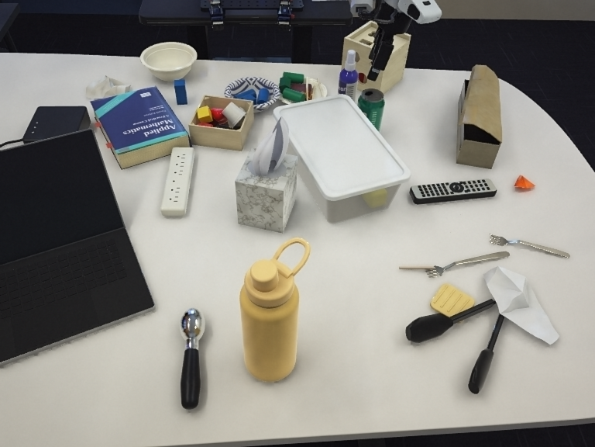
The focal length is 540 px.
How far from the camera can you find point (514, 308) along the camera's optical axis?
39.32 inches

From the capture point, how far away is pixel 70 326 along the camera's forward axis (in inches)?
37.47

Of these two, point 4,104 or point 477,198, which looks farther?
point 4,104

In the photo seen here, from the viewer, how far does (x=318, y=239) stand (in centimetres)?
112.9

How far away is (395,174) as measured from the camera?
1.114m

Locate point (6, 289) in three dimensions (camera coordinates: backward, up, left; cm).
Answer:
(-100.1, -12.4, 54.4)

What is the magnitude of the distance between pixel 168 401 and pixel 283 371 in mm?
194

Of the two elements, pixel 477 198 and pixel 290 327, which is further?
pixel 477 198

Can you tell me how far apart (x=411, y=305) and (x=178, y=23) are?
106.1 cm

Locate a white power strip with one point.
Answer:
(181, 162)

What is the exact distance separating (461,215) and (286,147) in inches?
17.03

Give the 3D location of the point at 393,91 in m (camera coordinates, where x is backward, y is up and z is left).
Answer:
(-1.526, 0.374, -0.275)

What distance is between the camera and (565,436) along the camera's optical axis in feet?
5.255

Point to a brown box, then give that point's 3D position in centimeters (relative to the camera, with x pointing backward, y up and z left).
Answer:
(476,129), at (-133.0, 23.4, -44.3)

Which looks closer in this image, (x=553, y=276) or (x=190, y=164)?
(x=553, y=276)

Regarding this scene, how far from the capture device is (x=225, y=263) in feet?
3.531

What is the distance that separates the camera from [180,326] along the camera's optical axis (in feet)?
3.068

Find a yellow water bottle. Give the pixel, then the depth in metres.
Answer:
[261,314], 0.762 metres

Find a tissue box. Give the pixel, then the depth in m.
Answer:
[263, 199], 1.077 m

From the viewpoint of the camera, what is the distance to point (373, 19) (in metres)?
1.015

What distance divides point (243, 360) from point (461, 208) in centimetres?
60.4
